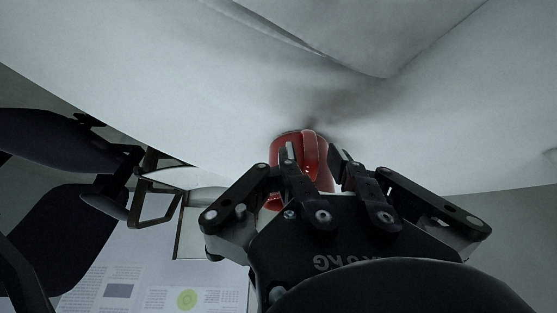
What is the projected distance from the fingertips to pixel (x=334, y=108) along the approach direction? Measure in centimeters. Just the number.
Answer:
2.9
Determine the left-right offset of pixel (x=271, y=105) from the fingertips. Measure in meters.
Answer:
left 0.036
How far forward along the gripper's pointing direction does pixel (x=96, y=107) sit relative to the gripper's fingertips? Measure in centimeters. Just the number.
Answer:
3.7
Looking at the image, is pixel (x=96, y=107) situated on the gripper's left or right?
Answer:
left
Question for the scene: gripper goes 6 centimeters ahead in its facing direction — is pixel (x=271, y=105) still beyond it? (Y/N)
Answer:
N
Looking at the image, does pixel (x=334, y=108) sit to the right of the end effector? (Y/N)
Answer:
Y
